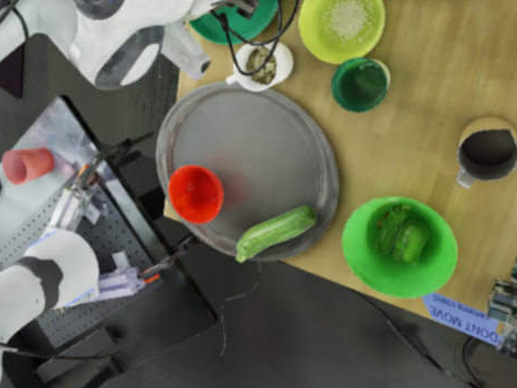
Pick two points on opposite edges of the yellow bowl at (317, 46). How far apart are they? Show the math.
Real size ≈ 11.8 cm
Opposite edges: (299, 19), (384, 19)
Size in the image = 384 - 299 = 85 px
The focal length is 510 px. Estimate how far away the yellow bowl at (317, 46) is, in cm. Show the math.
Distance = focal length * real size / size in the image = 510 * 11.8 / 85 = 70.8 cm
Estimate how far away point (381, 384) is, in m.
1.73
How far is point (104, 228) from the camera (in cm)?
111.2
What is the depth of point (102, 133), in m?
2.06
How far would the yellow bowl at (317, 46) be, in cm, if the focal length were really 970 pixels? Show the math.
Distance = focal length * real size / size in the image = 970 * 11.8 / 85 = 134.7 cm
